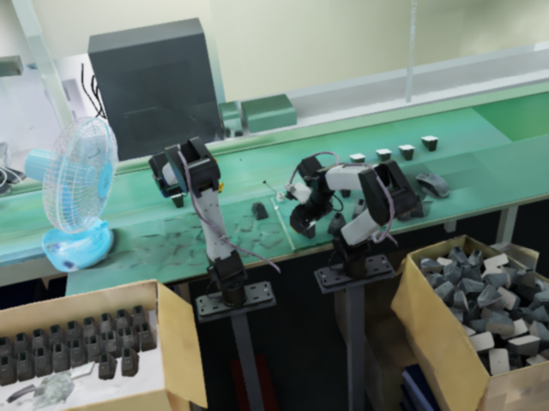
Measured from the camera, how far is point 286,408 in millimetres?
2000

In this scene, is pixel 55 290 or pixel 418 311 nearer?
pixel 418 311

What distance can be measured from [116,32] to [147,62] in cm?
21.0

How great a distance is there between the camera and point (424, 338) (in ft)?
4.925

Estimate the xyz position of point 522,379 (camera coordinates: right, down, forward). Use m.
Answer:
(0.576, 0.405, 1.263)

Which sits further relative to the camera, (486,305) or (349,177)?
(486,305)

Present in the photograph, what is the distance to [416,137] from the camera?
2.071 m

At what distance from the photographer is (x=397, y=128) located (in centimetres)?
214.2

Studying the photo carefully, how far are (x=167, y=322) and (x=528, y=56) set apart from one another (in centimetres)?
211.9

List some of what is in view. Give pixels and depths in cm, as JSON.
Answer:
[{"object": "dock", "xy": [45, 365], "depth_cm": 134.8}, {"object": "blue desk fan", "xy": [86, 247], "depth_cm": 164.0}, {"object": "charger", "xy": [454, 272], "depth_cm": 152.2}]

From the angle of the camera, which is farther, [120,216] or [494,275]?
[120,216]

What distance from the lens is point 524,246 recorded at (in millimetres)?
2562

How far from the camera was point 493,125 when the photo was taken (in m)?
2.086

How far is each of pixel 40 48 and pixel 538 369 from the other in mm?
1735

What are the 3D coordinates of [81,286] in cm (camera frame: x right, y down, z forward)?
(-56.2, 23.6, 158.4)

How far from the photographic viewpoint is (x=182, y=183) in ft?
4.241

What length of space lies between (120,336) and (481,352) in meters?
0.918

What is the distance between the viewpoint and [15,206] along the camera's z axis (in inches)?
77.14
